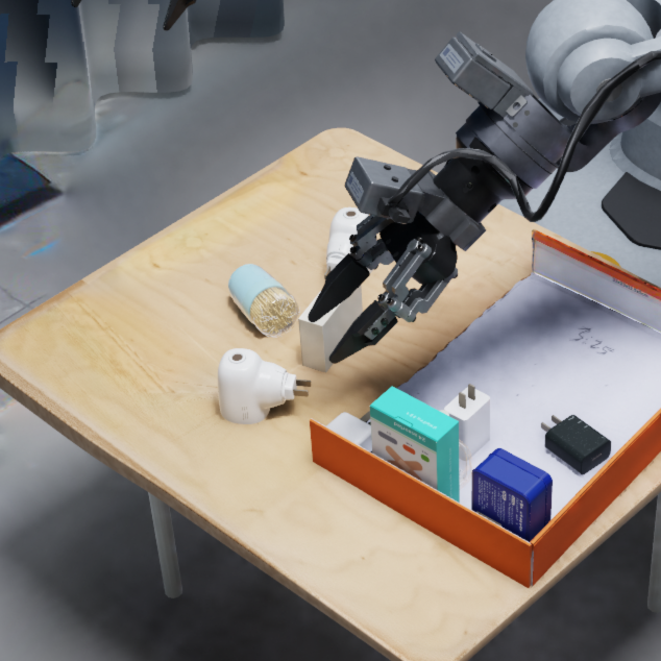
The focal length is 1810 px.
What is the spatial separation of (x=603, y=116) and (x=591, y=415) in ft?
0.948

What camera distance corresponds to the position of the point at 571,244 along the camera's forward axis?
167.2cm

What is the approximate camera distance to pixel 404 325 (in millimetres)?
1598

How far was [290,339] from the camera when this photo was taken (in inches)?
62.70

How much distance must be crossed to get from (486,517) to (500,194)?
243mm

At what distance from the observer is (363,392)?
1.536m

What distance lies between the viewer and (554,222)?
1841 millimetres

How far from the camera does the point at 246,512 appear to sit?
1.438 metres

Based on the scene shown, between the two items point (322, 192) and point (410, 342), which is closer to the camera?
point (410, 342)

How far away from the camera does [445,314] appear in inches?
63.28

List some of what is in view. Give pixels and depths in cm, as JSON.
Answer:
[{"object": "white plug", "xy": [247, 397], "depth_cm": 149.4}, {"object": "black charger", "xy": [582, 455], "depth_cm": 143.3}, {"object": "light blue toothpick holder", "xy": [249, 279], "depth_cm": 159.4}]

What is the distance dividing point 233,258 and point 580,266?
0.324m

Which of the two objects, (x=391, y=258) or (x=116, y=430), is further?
(x=116, y=430)

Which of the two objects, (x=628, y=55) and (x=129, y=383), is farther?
(x=129, y=383)

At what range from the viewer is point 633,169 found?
6.189 feet

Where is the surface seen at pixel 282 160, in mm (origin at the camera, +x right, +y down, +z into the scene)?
(-48, -169, 1797)

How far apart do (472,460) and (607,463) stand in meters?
0.123

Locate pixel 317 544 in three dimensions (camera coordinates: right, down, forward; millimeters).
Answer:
(-10, 167, 1408)
